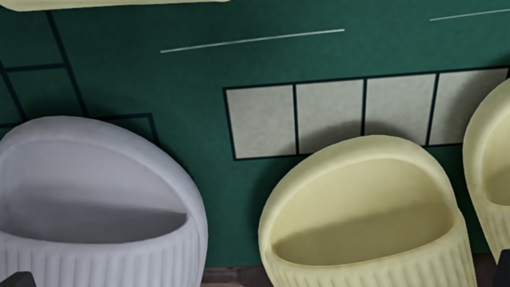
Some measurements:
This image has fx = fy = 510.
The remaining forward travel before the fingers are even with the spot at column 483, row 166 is 105mm.
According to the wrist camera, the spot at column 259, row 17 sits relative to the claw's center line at 22mm up.
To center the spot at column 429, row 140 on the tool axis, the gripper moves 84mm right and 40mm down.
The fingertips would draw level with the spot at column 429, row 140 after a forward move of 127mm.
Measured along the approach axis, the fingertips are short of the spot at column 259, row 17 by 120mm.
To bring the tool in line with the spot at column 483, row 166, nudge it right.
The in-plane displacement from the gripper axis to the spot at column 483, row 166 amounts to 101mm right and 41mm down.
